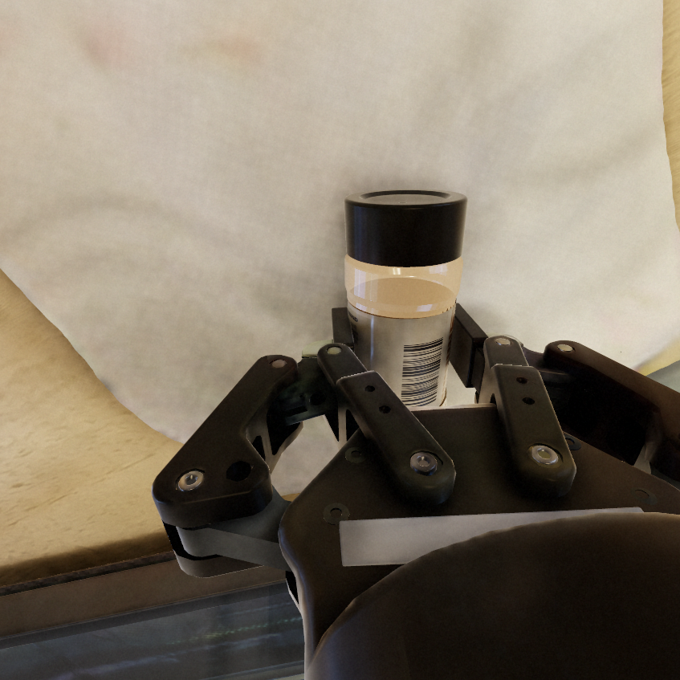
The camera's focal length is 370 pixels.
pixel (x=267, y=449) depth estimate	109 mm
far object pixel (x=348, y=485) vs pixel (x=325, y=34)	pixel (x=325, y=34)
3D dist pixel (x=55, y=486) to pixel (x=348, y=485)	247 mm
pixel (x=288, y=547) vs pixel (x=55, y=486) nearer	pixel (x=288, y=547)
nearer item, pixel (x=569, y=279) vs pixel (x=625, y=447)	pixel (x=625, y=447)
pixel (x=325, y=34)–pixel (x=288, y=547) distance	163 mm
